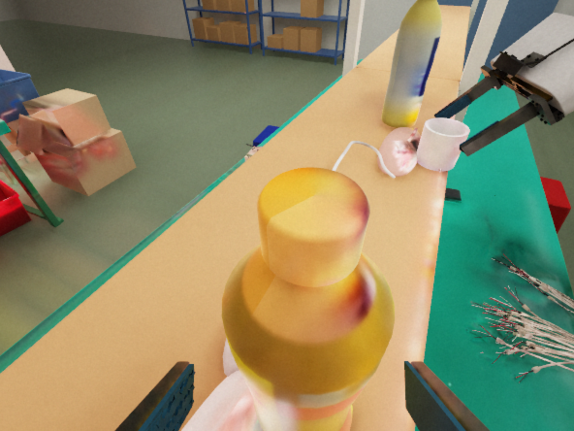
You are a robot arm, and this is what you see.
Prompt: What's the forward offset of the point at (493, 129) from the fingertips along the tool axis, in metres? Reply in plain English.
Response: Still 0.233 meters.

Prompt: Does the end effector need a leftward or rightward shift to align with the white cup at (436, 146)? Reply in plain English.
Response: Pretty sure it's right.

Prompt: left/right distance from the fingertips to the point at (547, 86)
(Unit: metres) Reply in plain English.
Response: My estimate is 0.296 meters right.

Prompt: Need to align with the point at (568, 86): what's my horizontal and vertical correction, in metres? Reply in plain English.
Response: Adjust 0.307 meters right and 0.227 meters up.

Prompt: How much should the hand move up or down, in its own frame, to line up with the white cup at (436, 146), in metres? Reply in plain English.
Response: Jog 0.188 meters up.

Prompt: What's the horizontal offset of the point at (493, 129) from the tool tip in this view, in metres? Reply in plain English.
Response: Just about 0.258 meters right.

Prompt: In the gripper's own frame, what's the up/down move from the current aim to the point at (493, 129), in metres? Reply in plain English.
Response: About 0.196 meters up.

